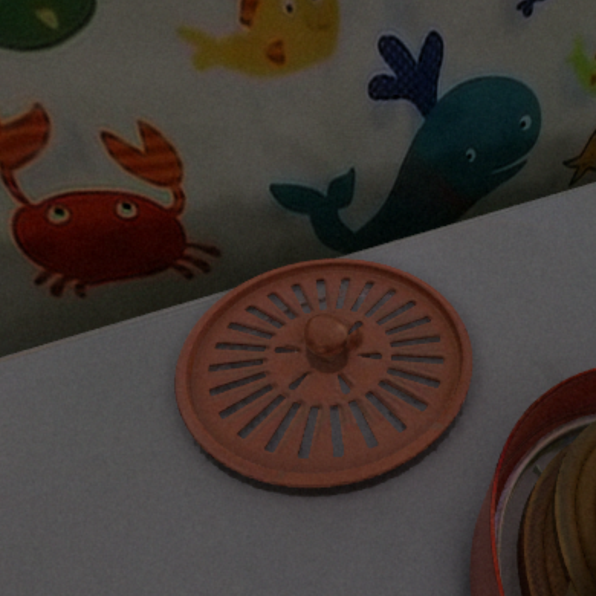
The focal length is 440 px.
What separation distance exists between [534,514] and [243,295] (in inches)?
8.32

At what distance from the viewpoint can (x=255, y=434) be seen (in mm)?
217

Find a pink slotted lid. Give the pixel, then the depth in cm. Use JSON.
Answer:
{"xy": [310, 344], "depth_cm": 23.4}

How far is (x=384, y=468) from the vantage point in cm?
18.5

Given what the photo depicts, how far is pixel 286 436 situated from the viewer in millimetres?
213

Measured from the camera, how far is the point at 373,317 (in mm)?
265

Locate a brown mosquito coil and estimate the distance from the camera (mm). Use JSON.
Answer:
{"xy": [549, 587], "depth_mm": 116}

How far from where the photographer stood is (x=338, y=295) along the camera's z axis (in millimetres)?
286

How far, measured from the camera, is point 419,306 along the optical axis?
0.265m

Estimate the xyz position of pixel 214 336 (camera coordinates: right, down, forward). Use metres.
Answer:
(-0.043, 0.027, 0.273)

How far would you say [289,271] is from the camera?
303 mm

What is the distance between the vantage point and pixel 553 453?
0.174 meters

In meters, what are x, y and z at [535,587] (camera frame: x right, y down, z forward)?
(0.076, 0.093, 0.117)
